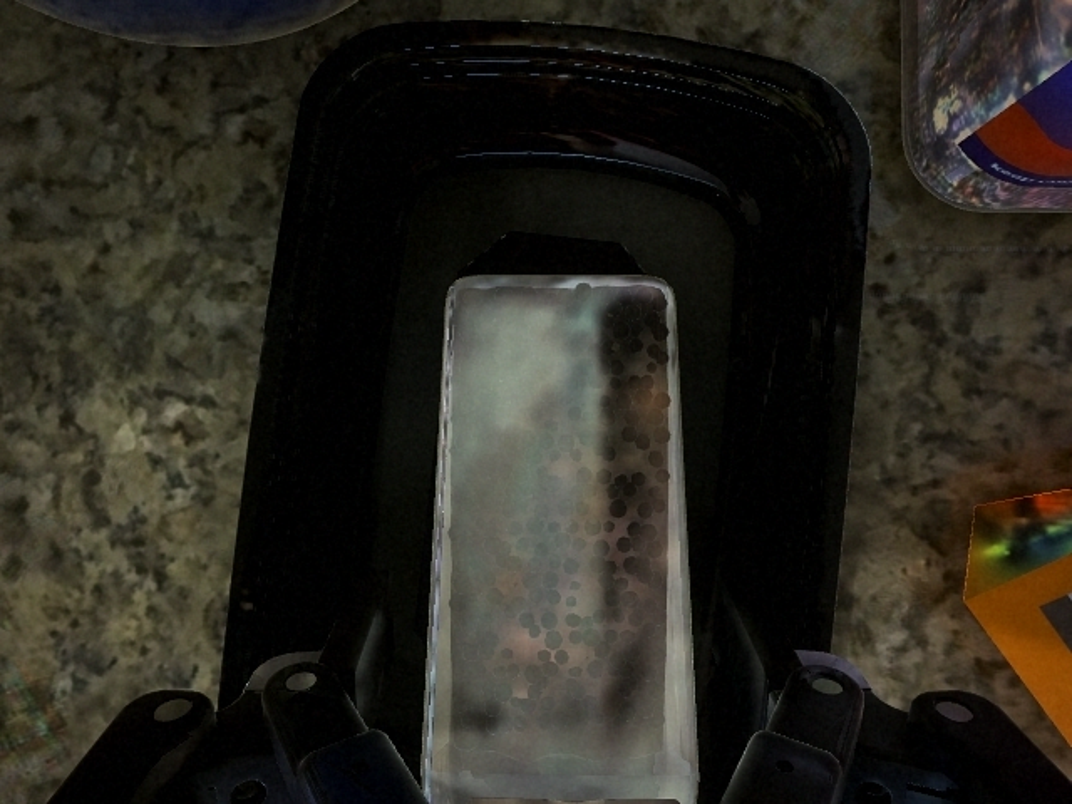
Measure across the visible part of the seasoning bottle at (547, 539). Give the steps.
Physical size ≈ 5.4 cm
Edge pixels: (432, 539), (688, 539)
Apparent size = 688 - 432 = 256 px
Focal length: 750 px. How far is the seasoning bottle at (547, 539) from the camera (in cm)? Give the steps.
Depth = focal length * physical size / apparent size = 750 * 5.4 / 256 = 15.8 cm
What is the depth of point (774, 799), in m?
0.092
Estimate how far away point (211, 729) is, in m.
0.116
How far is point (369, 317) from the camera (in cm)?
22.5
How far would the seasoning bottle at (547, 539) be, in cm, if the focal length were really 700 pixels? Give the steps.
Depth = focal length * physical size / apparent size = 700 * 5.4 / 256 = 14.8 cm
